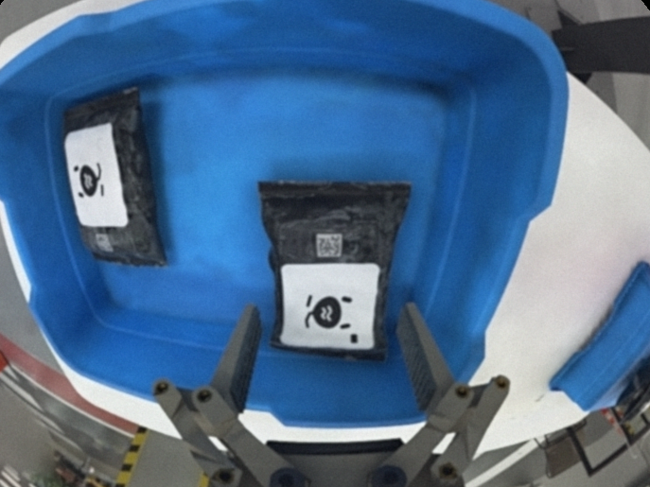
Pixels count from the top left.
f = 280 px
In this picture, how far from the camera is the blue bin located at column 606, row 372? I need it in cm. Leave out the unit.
20.5
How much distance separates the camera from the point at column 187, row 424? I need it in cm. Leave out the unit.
7.1
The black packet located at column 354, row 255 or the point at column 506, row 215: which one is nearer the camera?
point at column 506, row 215
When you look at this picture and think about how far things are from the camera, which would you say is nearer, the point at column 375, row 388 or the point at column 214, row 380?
point at column 214, row 380
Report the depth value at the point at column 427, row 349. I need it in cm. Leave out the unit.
11.1
